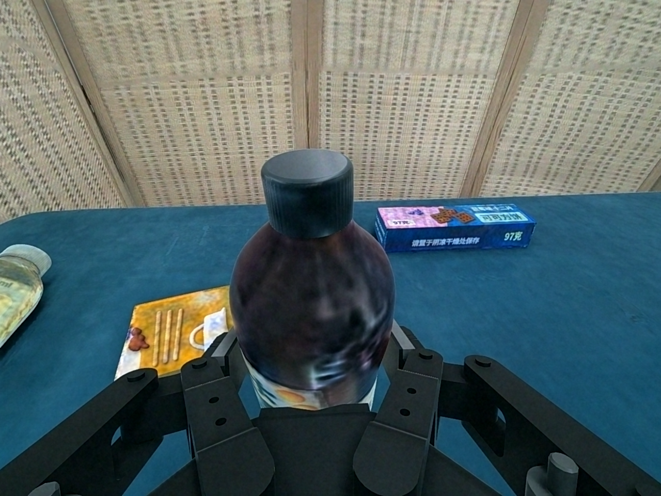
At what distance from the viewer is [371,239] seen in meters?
0.105

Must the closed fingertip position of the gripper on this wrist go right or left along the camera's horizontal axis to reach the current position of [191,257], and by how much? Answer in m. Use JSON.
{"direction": "left", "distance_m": 0.179}

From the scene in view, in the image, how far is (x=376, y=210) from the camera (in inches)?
18.91

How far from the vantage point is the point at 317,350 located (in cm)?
8.7

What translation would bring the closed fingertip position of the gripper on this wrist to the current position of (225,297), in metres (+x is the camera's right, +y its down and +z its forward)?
(-0.100, 0.004, 0.140)

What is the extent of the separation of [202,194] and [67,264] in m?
0.467

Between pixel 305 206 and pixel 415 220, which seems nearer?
pixel 305 206

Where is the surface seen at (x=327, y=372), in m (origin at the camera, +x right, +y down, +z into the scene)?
(-0.001, 0.042, 0.093)

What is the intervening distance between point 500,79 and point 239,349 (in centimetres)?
82.7

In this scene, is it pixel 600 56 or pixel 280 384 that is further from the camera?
pixel 600 56

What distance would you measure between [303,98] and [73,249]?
51.7 centimetres

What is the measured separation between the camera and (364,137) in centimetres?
70.8

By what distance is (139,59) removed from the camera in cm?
59.7

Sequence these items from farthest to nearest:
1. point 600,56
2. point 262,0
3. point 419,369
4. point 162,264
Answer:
point 600,56 → point 262,0 → point 162,264 → point 419,369

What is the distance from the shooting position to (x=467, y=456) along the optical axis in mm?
204

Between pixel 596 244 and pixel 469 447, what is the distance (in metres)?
0.390

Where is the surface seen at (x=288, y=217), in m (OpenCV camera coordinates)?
(-0.012, -0.009, 0.080)

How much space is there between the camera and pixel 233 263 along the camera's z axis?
0.364 metres

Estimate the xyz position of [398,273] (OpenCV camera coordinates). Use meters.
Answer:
(0.087, 0.032, 0.357)

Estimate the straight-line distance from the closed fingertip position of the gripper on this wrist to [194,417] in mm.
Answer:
83

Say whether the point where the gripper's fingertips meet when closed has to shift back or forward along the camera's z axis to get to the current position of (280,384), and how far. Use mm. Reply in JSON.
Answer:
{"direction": "back", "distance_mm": 46}

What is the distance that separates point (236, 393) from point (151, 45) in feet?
2.525

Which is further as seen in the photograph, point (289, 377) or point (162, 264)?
point (162, 264)

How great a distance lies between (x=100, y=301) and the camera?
0.310 metres

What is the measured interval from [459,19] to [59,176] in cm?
88.4

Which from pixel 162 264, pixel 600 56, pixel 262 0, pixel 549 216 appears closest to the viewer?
pixel 162 264

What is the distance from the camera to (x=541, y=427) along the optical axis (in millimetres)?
69
